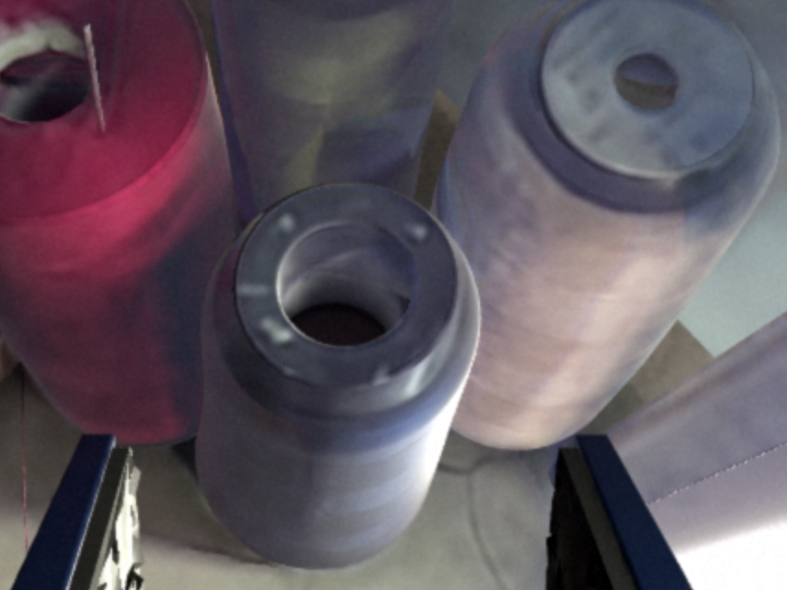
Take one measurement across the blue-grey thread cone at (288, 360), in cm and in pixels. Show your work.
Actual size ≈ 3.7 cm
Edge pixels: (200, 330), (452, 417)
Apparent size = √((452 − 200)² + (417 − 330)²) = 267 px
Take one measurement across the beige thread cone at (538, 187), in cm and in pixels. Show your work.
Actual size ≈ 4.4 cm
Edge pixels: (454, 130), (694, 295)
Apparent size = √((694 − 454)² + (295 − 130)²) = 291 px
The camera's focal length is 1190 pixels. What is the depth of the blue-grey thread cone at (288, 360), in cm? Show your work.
Distance = focal length × actual size / apparent size = 1190 × 3.7 / 267 = 16.5 cm
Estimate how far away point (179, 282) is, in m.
0.183
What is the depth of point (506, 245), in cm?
17.3
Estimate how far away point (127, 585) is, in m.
0.129
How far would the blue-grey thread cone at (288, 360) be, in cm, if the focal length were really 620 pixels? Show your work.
Distance = focal length × actual size / apparent size = 620 × 3.7 / 267 = 8.6 cm
